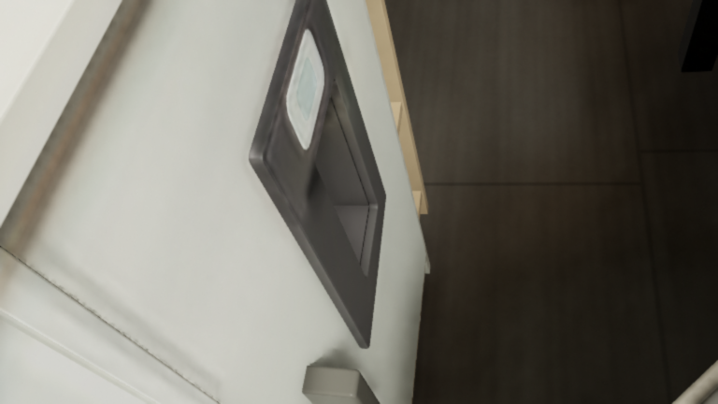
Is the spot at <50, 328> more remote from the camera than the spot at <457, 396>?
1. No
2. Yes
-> 1
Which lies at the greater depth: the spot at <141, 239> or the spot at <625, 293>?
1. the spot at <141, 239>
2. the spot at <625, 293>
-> 2
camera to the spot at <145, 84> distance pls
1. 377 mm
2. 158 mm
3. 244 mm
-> 2
